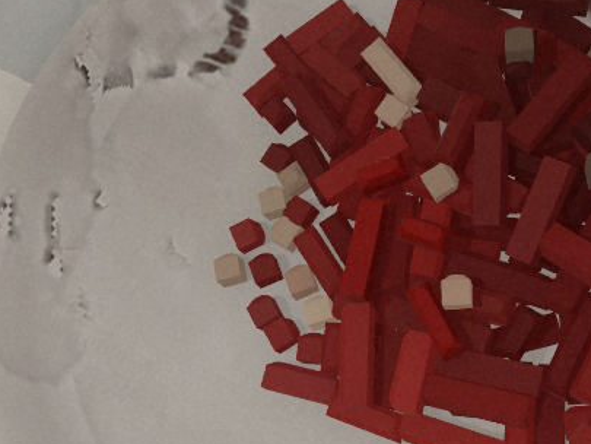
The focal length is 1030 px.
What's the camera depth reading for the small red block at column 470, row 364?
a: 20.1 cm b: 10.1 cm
a: 20.1 cm

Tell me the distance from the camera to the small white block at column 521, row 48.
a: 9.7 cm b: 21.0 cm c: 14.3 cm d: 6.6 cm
b: 21.0 cm

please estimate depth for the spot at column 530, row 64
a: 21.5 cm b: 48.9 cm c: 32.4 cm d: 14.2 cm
a: 21.5 cm

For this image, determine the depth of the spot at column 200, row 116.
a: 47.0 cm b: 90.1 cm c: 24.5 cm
c: 24.5 cm

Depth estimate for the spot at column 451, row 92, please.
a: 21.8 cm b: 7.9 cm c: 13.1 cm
a: 21.8 cm

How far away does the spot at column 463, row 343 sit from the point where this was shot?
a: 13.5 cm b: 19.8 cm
b: 19.8 cm

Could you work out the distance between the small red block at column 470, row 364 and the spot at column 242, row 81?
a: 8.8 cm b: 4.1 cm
a: 8.8 cm

